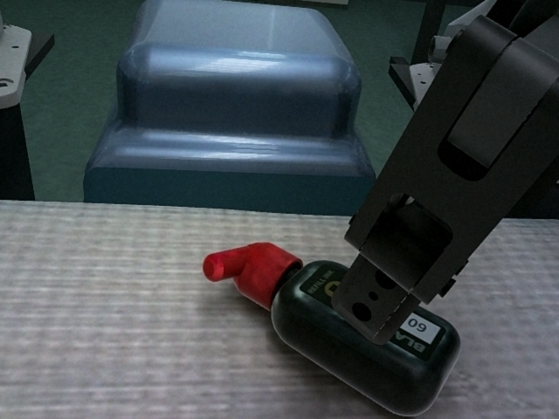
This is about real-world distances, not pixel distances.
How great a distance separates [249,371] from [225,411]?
0.072 ft

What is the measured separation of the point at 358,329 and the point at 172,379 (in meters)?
0.091

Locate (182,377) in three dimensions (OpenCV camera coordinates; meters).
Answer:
(-0.040, 0.069, 0.225)

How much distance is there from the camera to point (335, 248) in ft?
1.011

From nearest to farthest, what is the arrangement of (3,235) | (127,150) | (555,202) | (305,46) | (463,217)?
1. (463,217)
2. (3,235)
3. (555,202)
4. (127,150)
5. (305,46)

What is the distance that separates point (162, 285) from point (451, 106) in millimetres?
200

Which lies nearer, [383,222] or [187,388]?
[383,222]

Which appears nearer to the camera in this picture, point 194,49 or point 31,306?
point 31,306

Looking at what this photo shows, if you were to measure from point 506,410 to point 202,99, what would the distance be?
1.113 feet

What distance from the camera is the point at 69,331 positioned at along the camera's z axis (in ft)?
0.779

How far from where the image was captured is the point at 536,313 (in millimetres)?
283

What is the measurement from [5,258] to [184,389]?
119mm

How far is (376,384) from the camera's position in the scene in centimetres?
21.2

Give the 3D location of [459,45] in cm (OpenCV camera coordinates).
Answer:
(3.0, -2.7, 9.1)

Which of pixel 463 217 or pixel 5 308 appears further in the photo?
pixel 5 308

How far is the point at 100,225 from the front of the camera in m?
0.300

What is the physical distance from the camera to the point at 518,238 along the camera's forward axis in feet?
1.109

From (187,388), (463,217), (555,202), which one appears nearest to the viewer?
(463,217)

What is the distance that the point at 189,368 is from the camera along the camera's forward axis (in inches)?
9.01

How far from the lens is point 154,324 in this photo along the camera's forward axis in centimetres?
24.7

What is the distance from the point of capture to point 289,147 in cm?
49.6

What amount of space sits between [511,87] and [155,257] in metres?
0.225

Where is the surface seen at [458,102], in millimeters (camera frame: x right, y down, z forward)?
(31, -19, 95)
